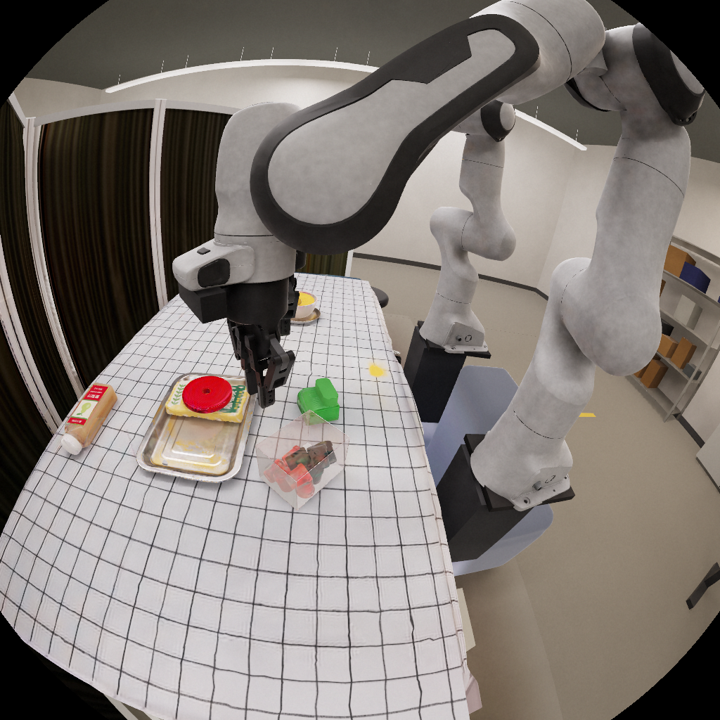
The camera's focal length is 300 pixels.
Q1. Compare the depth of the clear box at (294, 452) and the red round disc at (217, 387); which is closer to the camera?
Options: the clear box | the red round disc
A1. the clear box

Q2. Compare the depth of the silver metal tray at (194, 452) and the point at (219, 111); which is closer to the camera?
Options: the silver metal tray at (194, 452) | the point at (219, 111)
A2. the silver metal tray at (194, 452)

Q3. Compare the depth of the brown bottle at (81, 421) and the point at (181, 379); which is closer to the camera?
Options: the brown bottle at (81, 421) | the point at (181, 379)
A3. the brown bottle at (81, 421)

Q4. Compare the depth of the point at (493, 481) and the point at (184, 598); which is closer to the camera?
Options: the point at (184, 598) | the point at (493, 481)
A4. the point at (184, 598)

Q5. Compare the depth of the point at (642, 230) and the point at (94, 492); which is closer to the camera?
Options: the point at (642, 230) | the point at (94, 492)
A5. the point at (642, 230)

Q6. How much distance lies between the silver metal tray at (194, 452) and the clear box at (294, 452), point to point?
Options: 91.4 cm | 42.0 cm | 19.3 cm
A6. 19.3 cm

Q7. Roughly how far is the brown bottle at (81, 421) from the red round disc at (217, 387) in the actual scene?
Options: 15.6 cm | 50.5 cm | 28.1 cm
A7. 28.1 cm

